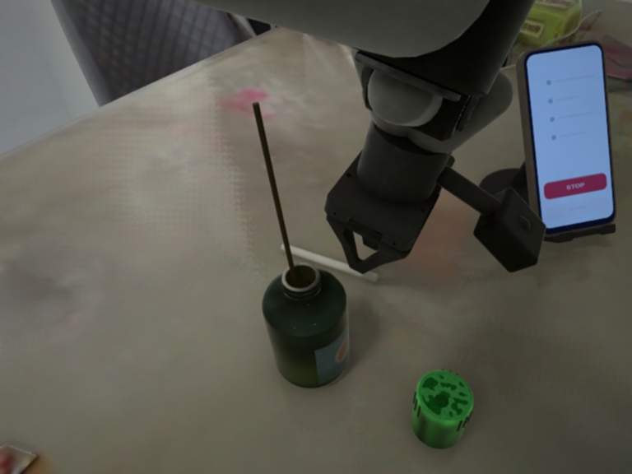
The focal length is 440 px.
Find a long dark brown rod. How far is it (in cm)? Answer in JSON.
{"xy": [267, 161], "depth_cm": 24.7}
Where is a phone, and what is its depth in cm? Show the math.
Pixel: (559, 183)
Opposite edges: (558, 44), (577, 231)
Apparent span = √((577 - 558)² + (231 - 44)²) = 188 px
Real span ≈ 16.8 cm
Depth = focal length × real span / apparent span = 440 × 16.8 / 188 = 39.3 cm
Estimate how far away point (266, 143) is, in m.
0.24
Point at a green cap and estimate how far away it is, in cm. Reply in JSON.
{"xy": [443, 421], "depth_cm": 27.9}
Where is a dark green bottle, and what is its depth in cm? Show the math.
Pixel: (321, 306)
Opposite edges: (266, 329), (347, 322)
Apparent span = √((347 - 266)² + (329 - 322)²) = 81 px
Real span ≈ 5.7 cm
Depth = focal length × real span / apparent span = 440 × 5.7 / 81 = 31.0 cm
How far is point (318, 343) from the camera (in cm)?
29.9
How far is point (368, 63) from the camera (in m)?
0.17
